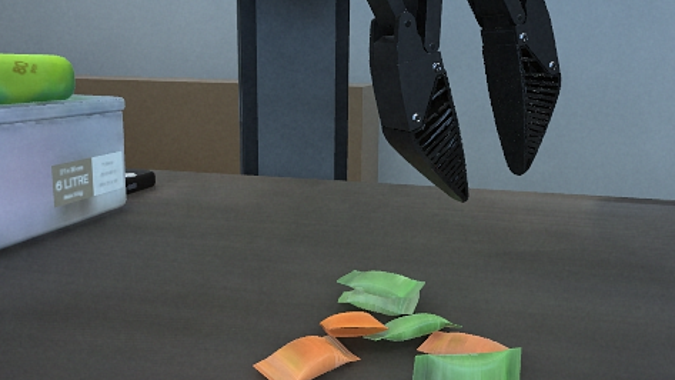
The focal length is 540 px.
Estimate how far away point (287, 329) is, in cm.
29.4
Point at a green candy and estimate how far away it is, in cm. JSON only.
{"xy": [405, 287], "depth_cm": 30.8}
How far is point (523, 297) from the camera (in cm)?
34.0
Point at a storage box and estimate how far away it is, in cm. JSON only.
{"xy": [72, 106], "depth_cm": 44.7}
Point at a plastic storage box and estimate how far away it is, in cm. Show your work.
Pixel: (72, 157)
Edge pixels: (13, 122), (26, 239)
Span in the image = sqrt((26 - 13)^2 + (239 - 122)^2) = 118 px
Actual span ≈ 9.1 cm
Distance = focal length * actual span / span in the image = 540 * 9.1 / 118 = 41.6 cm
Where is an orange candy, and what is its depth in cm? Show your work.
Pixel: (281, 370)
Edge pixels: (297, 338), (313, 378)
Span in the image = sqrt((313 - 297)^2 + (378 - 338)^2) = 43 px
Actual span ≈ 2.1 cm
Distance = focal length * actual span / span in the image = 540 * 2.1 / 43 = 26.4 cm
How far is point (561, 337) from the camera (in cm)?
29.1
